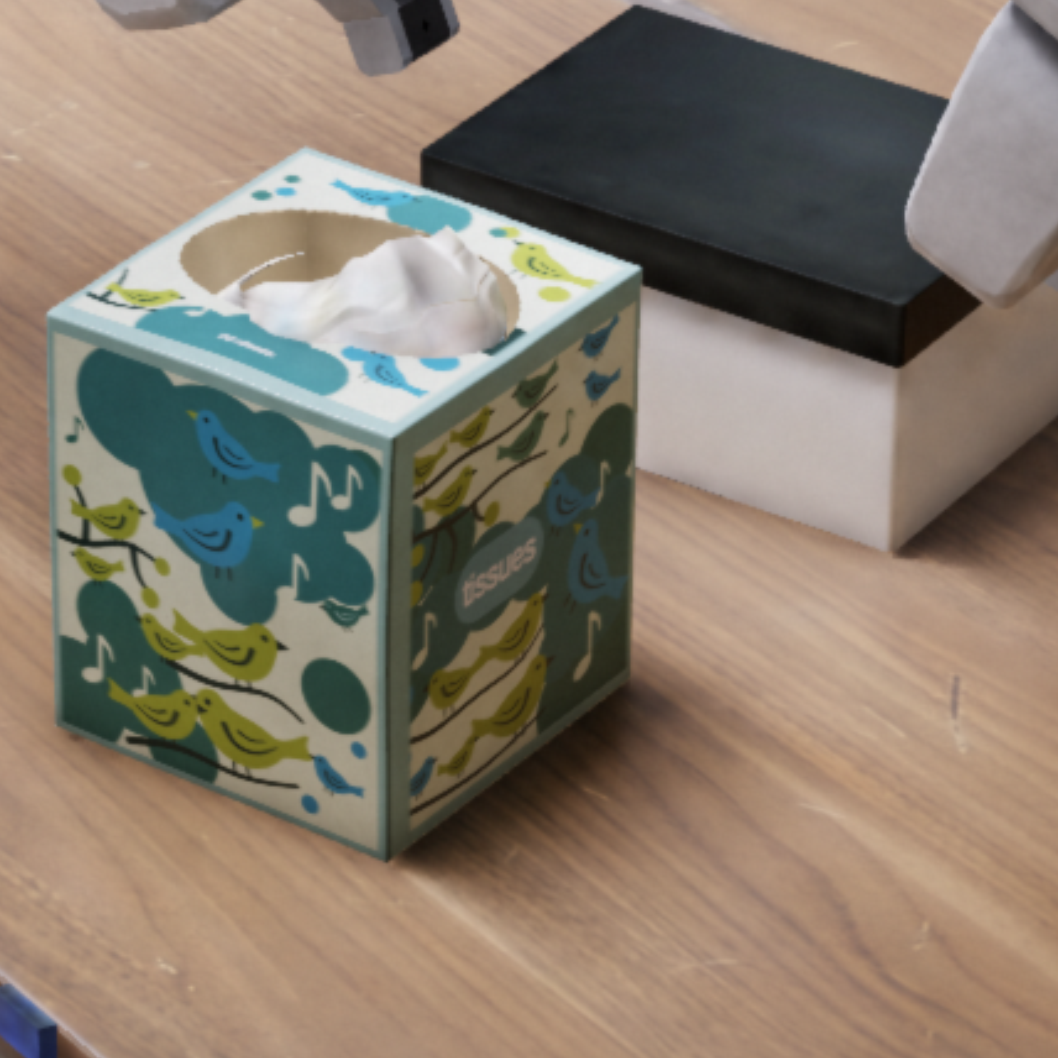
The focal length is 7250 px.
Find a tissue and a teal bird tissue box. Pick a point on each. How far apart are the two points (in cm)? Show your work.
Tissue: at (364, 290), depth ≈ 185.4 cm
Teal bird tissue box: at (300, 574), depth ≈ 185.5 cm
Gap across the image ≈ 7.5 cm
Depth gap = 185.5 - 185.4 = 0.1 cm
Straight-line distance = √(gap across the image² + depth gap²) = √(7.5² + 0.1²) = 7.5 cm
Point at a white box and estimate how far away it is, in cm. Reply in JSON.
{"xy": [767, 433], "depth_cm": 203.0}
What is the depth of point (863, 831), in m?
1.900
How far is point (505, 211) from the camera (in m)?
2.047
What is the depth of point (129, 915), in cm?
185.7
